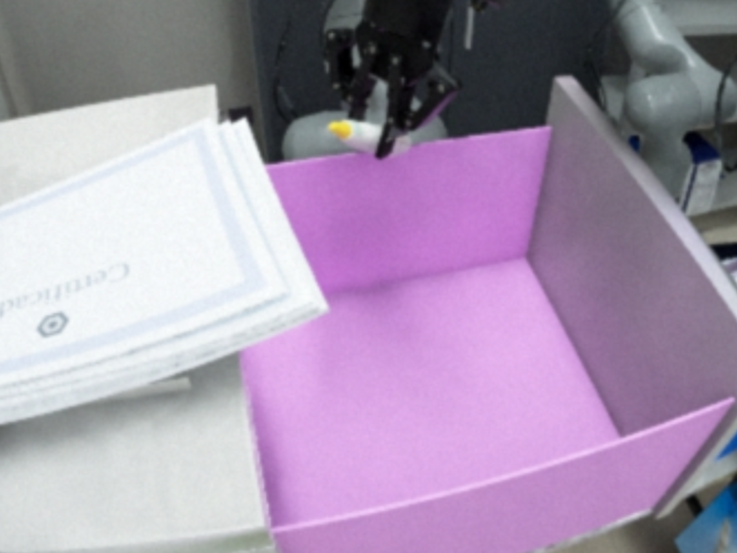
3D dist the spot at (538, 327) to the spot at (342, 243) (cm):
28
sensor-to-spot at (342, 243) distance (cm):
81
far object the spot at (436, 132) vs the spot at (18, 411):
spot at (436, 132)
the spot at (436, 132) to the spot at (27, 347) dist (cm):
72
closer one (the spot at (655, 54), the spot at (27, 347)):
spot at (27, 347)
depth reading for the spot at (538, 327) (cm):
84
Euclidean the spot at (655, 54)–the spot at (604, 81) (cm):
95
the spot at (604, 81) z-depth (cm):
197
